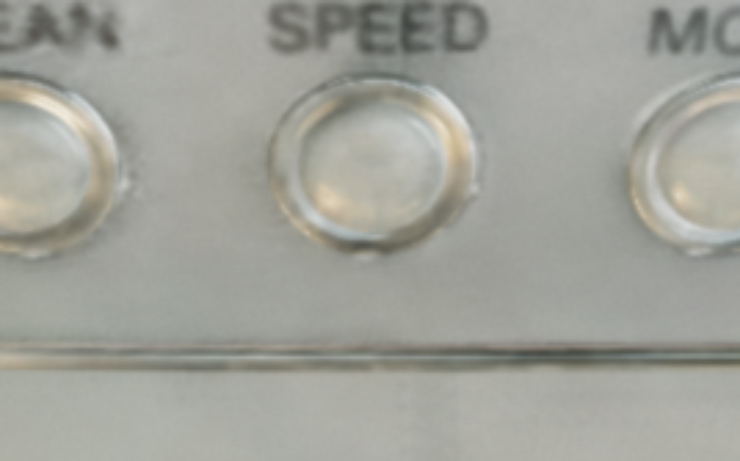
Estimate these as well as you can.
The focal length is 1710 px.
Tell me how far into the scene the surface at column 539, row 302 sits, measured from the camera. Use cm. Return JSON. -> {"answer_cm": 12.8}
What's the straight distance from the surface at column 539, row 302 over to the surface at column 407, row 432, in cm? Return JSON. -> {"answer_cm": 1.7}
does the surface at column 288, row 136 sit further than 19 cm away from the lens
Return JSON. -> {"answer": false}
